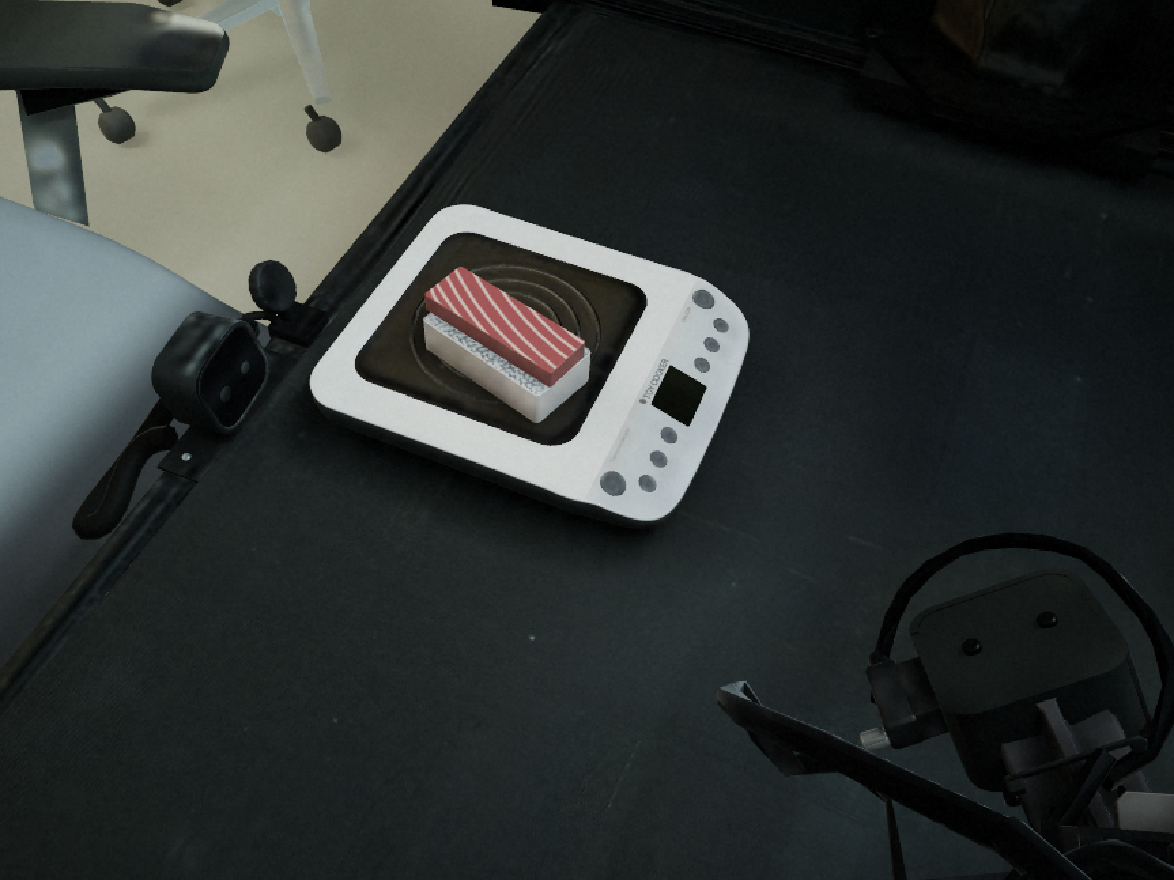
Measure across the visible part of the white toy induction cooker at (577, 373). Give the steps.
Physical size ≈ 18.2 cm
Opposite edges: (371, 295), (718, 426)
Apparent size = √((718 − 371)² + (426 − 295)²) = 371 px
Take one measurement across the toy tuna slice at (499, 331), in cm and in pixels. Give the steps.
Physical size ≈ 2.7 cm
Opposite edges: (489, 349), (519, 300)
Apparent size = √((519 − 489)² + (349 − 300)²) = 57 px
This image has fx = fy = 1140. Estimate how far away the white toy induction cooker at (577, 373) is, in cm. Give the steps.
Depth = focal length × physical size / apparent size = 1140 × 18.2 / 371 = 55.9 cm
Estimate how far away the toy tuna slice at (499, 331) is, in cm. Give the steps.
Depth = focal length × physical size / apparent size = 1140 × 2.7 / 57 = 54.0 cm
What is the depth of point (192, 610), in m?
0.483
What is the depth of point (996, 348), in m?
0.608
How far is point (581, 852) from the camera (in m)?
0.424
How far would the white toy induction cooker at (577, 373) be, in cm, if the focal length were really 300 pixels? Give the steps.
Depth = focal length × physical size / apparent size = 300 × 18.2 / 371 = 14.7 cm
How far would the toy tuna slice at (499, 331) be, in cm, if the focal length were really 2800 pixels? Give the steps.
Depth = focal length × physical size / apparent size = 2800 × 2.7 / 57 = 132.6 cm
